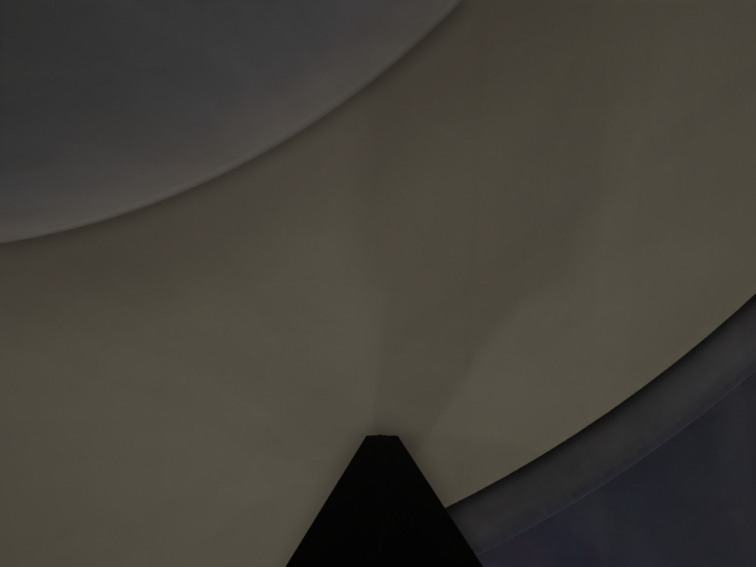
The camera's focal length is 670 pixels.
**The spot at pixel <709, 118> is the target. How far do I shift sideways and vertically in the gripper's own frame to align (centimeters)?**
It's 3.5 centimeters right and 3.6 centimeters up in the gripper's frame.

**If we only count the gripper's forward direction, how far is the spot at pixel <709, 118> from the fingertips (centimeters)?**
Around 0.6 centimeters to go.

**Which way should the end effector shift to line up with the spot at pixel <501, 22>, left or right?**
Easy: right.

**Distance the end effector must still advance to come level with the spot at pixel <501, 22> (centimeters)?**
Approx. 1.0 centimeters.

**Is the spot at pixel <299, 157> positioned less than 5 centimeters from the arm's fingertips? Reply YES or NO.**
YES.

